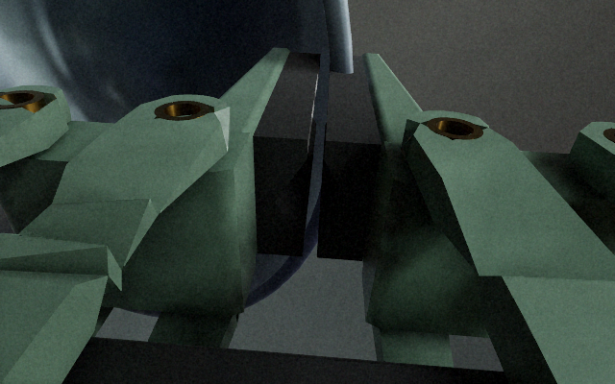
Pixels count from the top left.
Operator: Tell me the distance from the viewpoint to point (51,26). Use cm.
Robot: 18.5 cm
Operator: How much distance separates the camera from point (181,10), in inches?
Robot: 6.2 in
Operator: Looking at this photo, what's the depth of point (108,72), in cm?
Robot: 18.8 cm
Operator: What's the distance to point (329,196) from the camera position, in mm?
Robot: 68 mm
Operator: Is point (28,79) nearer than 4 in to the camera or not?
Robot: No
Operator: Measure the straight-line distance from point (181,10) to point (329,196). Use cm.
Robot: 13.0 cm
